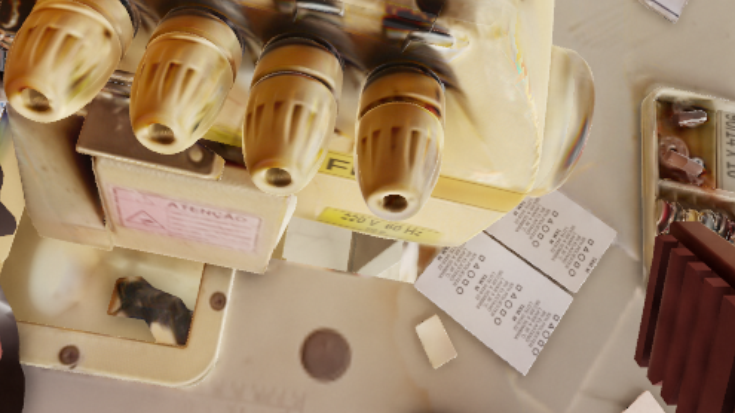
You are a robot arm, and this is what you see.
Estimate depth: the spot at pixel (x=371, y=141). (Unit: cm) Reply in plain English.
Relative to the camera, the spot at pixel (x=371, y=141) sits at a depth of 16.8 centimeters.

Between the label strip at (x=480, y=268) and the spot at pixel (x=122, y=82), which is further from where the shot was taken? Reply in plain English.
Of the spot at pixel (x=122, y=82) and the label strip at (x=480, y=268), the one with the larger depth is the label strip at (x=480, y=268).

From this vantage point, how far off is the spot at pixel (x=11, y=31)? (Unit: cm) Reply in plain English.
From where the picture was taken, the spot at pixel (x=11, y=31) is about 17.8 centimeters away.

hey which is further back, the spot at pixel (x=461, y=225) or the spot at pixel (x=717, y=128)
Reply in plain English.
In terms of distance to the camera, between the spot at pixel (x=461, y=225) and the spot at pixel (x=717, y=128) the larger belongs to the spot at pixel (x=717, y=128).

